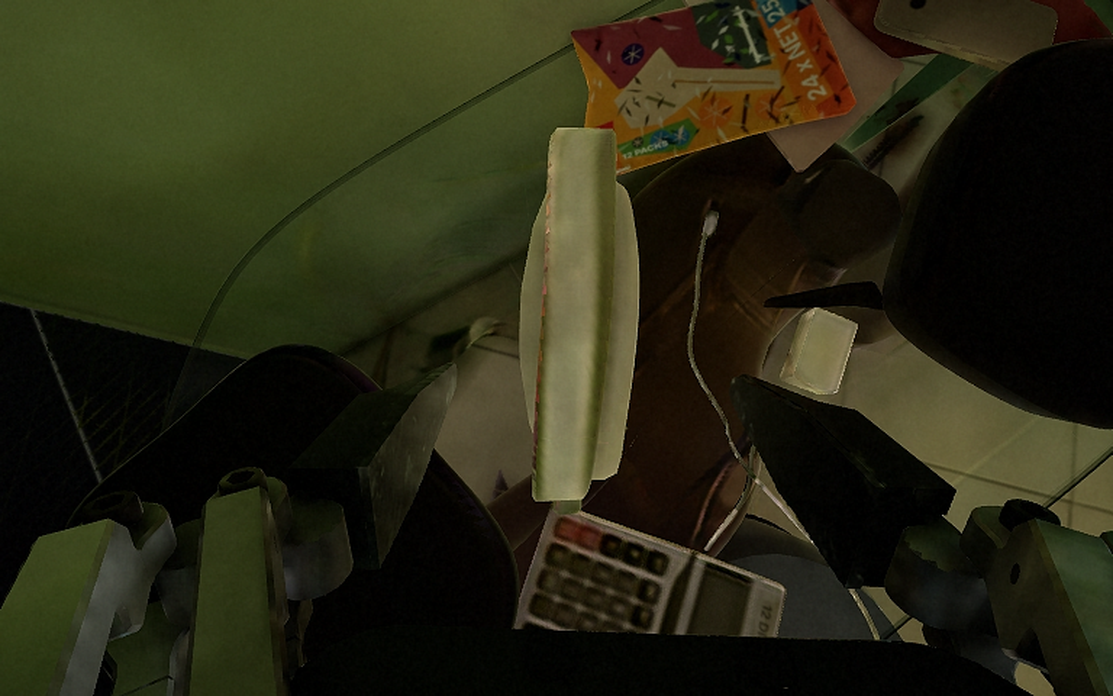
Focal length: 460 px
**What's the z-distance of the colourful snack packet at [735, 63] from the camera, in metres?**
0.406 metres

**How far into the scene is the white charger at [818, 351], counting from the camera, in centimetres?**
35.1 centimetres

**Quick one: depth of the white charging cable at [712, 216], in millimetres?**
390 millimetres

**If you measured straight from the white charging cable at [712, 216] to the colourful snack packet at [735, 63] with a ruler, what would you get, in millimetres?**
143 millimetres

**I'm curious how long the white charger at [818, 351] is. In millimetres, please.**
63 millimetres

